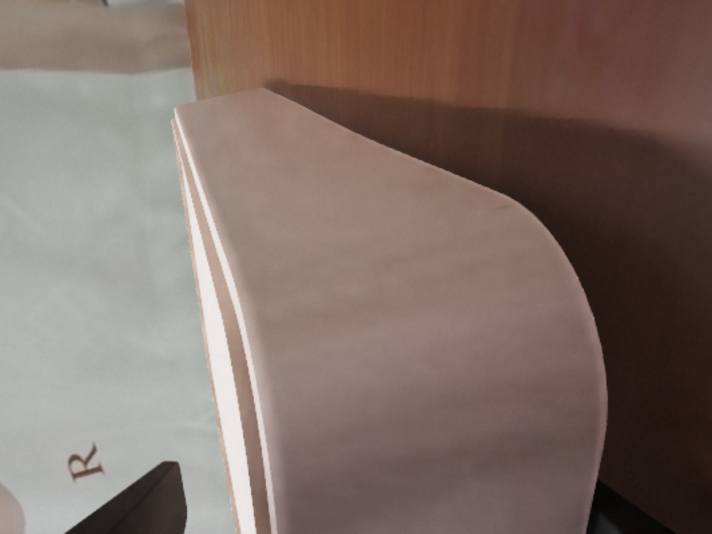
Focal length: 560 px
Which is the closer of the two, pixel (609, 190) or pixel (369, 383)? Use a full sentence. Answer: The nearer to the camera, of pixel (609, 190) and pixel (369, 383), is pixel (369, 383).
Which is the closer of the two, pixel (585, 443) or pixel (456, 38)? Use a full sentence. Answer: The nearer to the camera, of pixel (585, 443) and pixel (456, 38), is pixel (585, 443).
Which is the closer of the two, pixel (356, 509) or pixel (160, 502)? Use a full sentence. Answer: The nearer to the camera, of pixel (356, 509) and pixel (160, 502), is pixel (356, 509).
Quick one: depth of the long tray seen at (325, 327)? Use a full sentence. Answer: The distance between the camera and the long tray seen at (325, 327) comes out to 68mm.
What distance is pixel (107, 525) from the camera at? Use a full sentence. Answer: The distance between the camera and pixel (107, 525) comes out to 79mm.
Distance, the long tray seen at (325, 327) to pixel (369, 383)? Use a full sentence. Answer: The actual distance between the long tray seen at (325, 327) and pixel (369, 383) is close to 9mm.
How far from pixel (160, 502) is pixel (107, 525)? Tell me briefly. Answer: Going straight from pixel (107, 525) to pixel (160, 502) covers 17mm.
